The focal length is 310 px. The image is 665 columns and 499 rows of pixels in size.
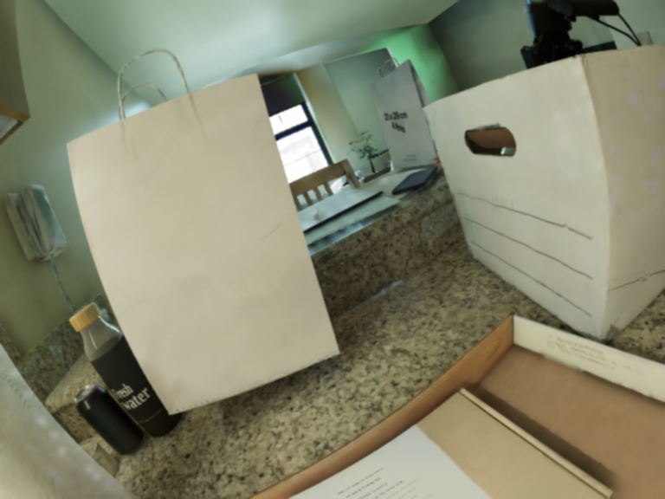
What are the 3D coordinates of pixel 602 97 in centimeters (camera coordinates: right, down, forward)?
(18.5, -10.4, 13.3)

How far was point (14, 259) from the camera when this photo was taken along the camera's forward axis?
46.0 cm

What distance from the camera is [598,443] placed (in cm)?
13.2

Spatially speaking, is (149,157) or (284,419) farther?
(284,419)

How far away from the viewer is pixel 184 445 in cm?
33.3

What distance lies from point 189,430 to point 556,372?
47.0 centimetres

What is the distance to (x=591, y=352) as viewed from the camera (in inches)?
7.17

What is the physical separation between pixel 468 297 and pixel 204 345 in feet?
1.128

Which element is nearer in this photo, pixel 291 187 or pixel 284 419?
pixel 284 419

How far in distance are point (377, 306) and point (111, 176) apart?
1.372 ft

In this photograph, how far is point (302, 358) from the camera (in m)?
0.344

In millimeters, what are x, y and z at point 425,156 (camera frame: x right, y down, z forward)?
(256, -256, 789)

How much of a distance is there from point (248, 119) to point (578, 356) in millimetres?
391

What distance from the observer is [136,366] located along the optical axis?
36.2 cm

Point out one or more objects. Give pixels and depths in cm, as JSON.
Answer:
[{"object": "flat gray laptop", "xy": [338, 204], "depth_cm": 72.2}, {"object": "large white paper bag", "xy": [171, 273], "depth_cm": 28.4}, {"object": "dark mobile phone", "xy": [416, 179], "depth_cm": 61.9}, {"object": "black drink can", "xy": [125, 431], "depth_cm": 33.6}]

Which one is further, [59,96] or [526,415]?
[59,96]

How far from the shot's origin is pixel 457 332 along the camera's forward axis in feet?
1.127

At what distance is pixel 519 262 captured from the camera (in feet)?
1.067
